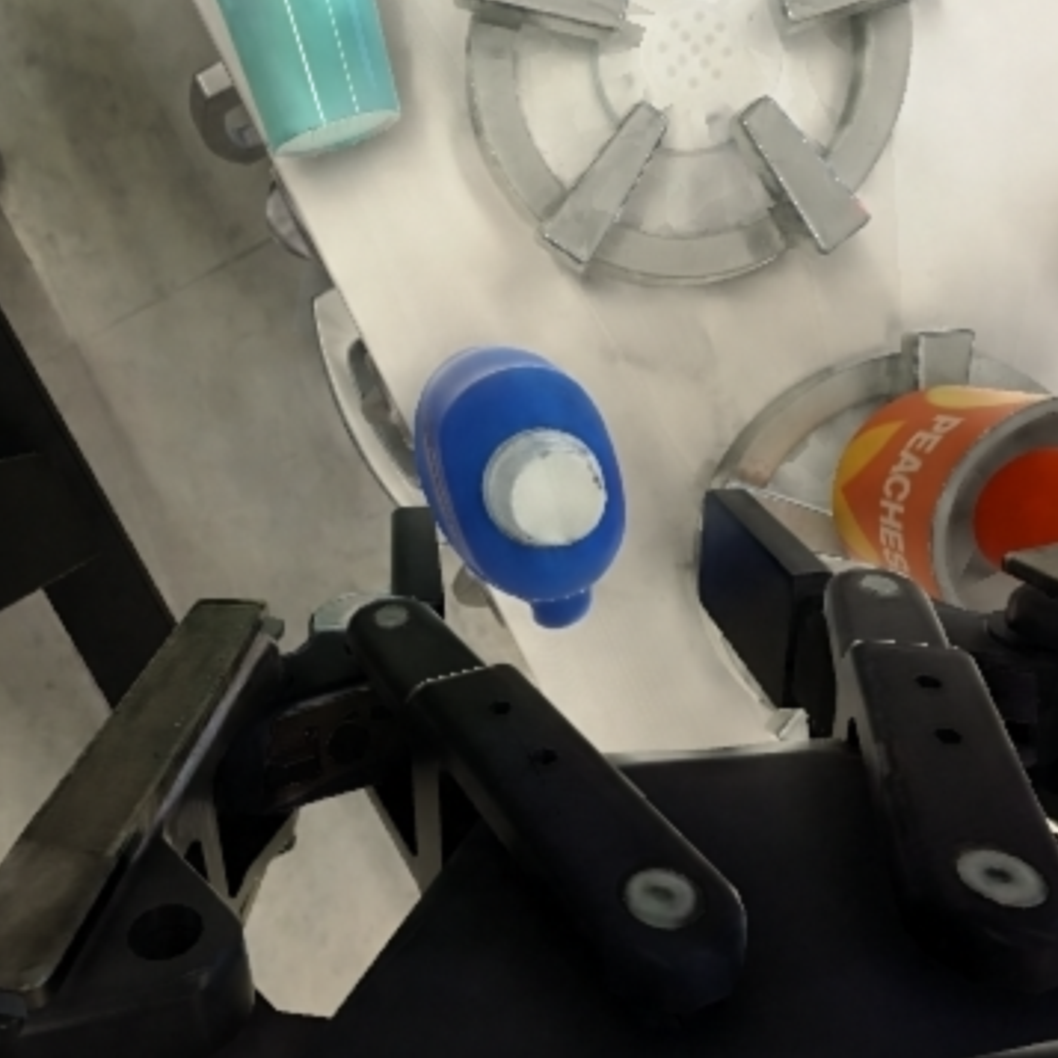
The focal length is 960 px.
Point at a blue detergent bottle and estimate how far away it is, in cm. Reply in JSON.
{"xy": [496, 389], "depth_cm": 21.9}
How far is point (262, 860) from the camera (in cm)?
11.7
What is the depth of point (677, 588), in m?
0.320
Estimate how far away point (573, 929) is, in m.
0.075
